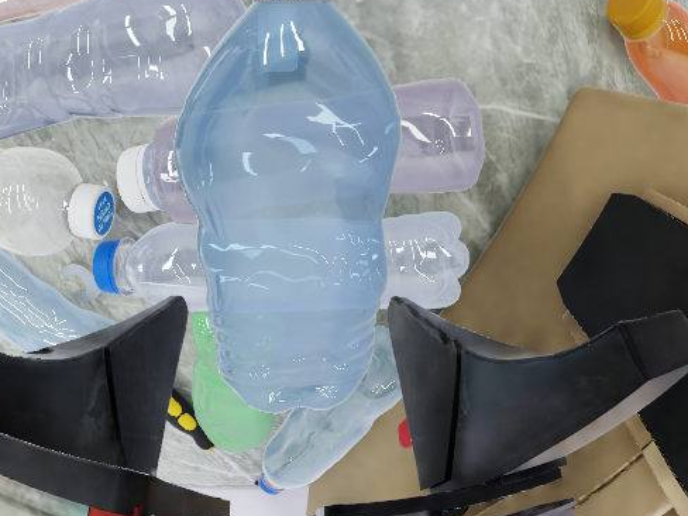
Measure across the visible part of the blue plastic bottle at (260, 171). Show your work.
True span ~ 7.7 cm
Edge pixels: (174, 163), (391, 185)
Span in the image = sqrt((391 - 174)**2 + (185 - 163)**2) = 218 px
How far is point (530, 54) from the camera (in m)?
0.169
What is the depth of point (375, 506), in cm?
6.2
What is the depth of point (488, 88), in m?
0.180
